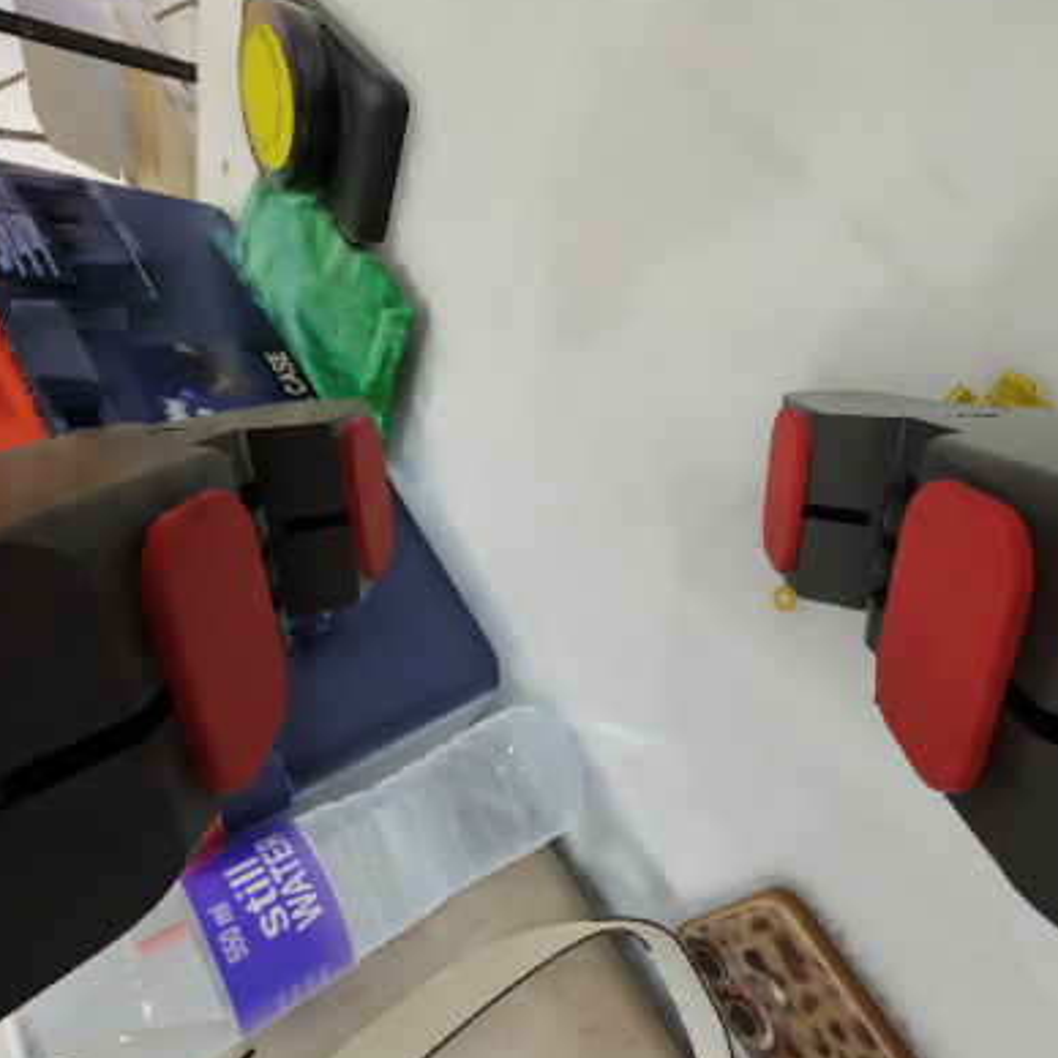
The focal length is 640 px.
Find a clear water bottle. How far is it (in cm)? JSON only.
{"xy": [252, 903], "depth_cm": 20.9}
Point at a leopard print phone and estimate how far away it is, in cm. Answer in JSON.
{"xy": [770, 1004], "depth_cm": 23.7}
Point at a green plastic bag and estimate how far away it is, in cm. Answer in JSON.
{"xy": [331, 312], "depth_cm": 29.3}
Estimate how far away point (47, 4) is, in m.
1.15
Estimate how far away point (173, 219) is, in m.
0.38
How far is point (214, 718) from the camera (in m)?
0.07
